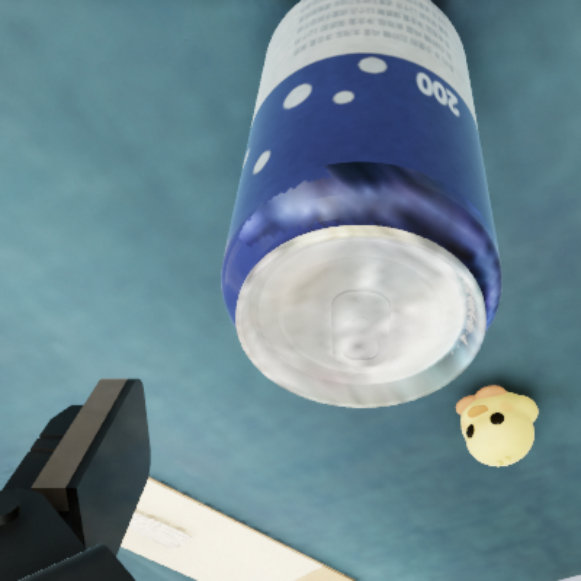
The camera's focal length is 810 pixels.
Q: Along the approach direction, how far is the yellow duck @ (507, 421) past the fingertips?
Options: 16.6 centimeters | 8.8 centimeters
A: 16.6 centimeters
Q: How far to the left or right of where the gripper is pointing is the blue white drink can @ (317, 217), in cm?
A: Left 1.0 centimeters.
Q: Give the end-effector-frame move to the point at (272, 236), all three parts.
Options: left 2.0 centimeters, then up 3.0 centimeters, then forward 1.7 centimeters | left 2.0 centimeters, then down 3.0 centimeters, then forward 1.7 centimeters
A: left 2.0 centimeters, then up 3.0 centimeters, then forward 1.7 centimeters
Q: Forward distance along the tool axis, fingertips to the blue white drink can @ (317, 217), in cm?
A: 1.5 centimeters.
Q: The yellow duck @ (507, 421): lateral and vertical shift needed to align the TCP?
Options: right 6.3 centimeters, then down 10.3 centimeters | left 6.3 centimeters, then up 10.3 centimeters | left 6.3 centimeters, then down 10.3 centimeters | right 6.3 centimeters, then up 10.3 centimeters
A: right 6.3 centimeters, then down 10.3 centimeters
Q: What is the remaining forward travel for the fingers to reach the point at (522, 116)?
Options: 13.6 centimeters | 3.9 centimeters | 25.7 centimeters | 7.3 centimeters
A: 13.6 centimeters
Q: fingers to the point at (429, 414) how far
Options: 23.1 centimeters | 14.0 centimeters
A: 23.1 centimeters
Q: State whether the point at (522, 116) appears left or right of the gripper.
Options: left | right
A: right
